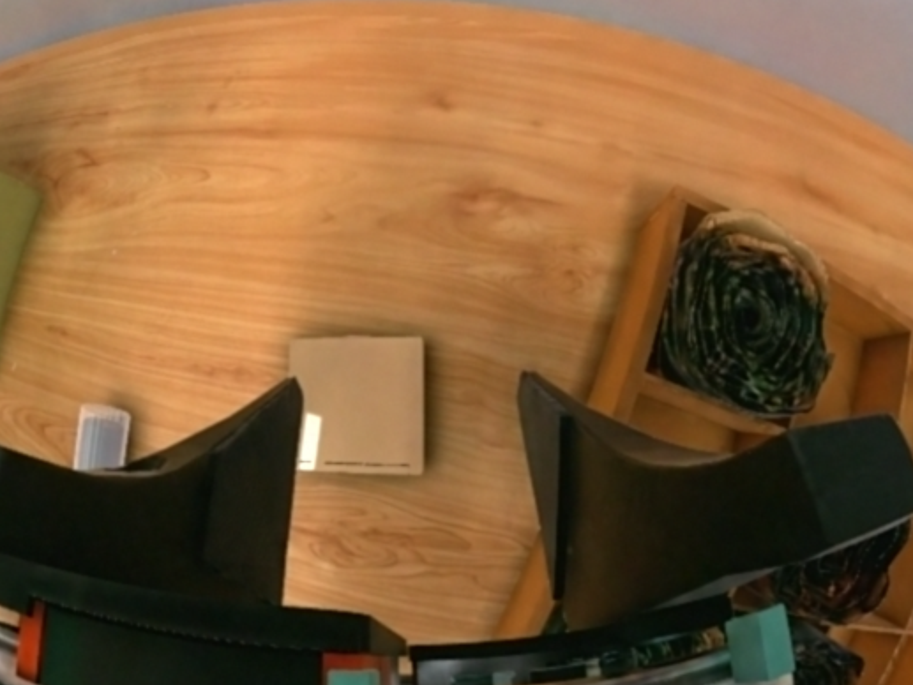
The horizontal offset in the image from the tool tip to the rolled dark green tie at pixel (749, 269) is 14.6 cm right.
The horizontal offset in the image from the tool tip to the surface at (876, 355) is 27.4 cm right.
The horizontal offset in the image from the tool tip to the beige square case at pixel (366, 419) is 2.3 cm left.
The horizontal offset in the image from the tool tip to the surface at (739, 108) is 21.4 cm right.
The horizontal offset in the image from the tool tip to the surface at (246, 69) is 10.9 cm left.
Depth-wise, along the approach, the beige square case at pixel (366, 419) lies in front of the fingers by 2.8 cm.
